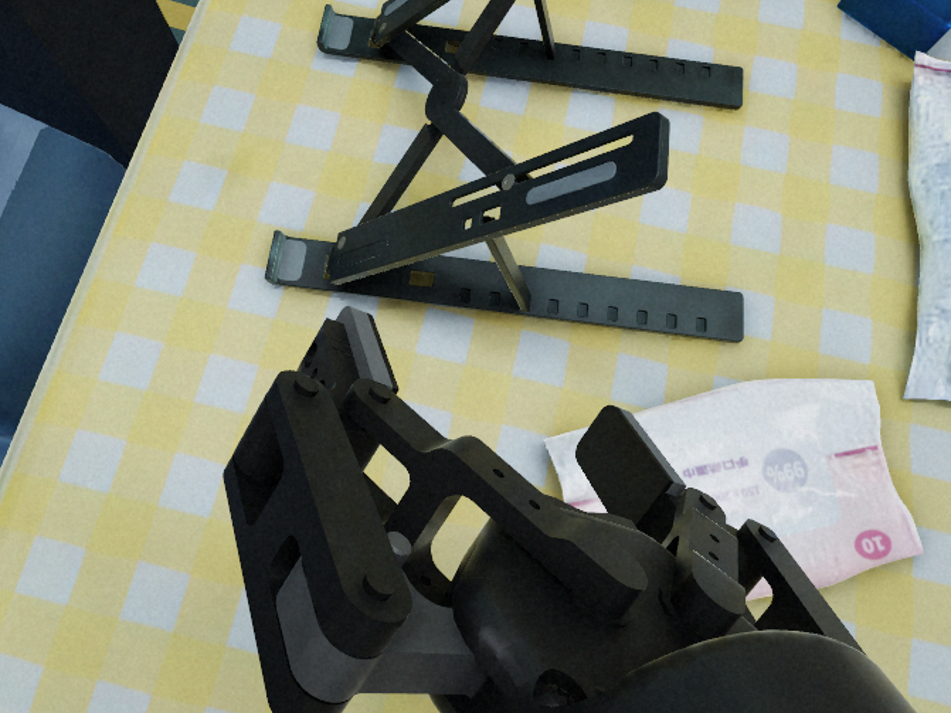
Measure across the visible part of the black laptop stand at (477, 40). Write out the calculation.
Actual size ≈ 26.8 cm
Opposite edges: (322, 21), (743, 74)
Size in pixels = √((743 − 322)² + (74 − 21)²) = 424 px
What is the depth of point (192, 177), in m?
0.478
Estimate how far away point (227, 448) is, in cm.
42.3
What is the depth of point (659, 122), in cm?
28.1
